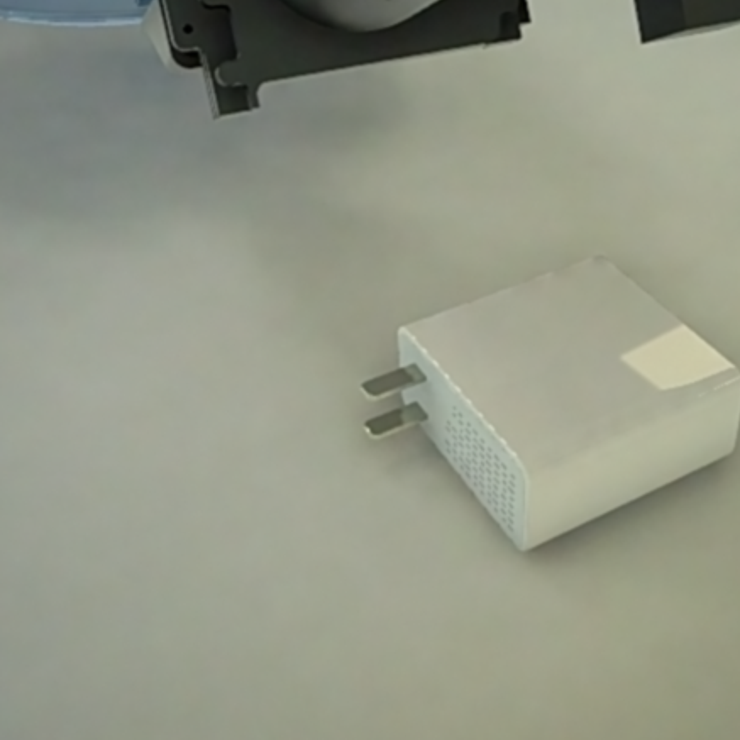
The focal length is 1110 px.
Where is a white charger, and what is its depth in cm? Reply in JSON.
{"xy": [629, 412], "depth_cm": 24.5}
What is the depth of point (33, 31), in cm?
48.5
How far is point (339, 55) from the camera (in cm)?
28.8
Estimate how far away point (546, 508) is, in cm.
24.0
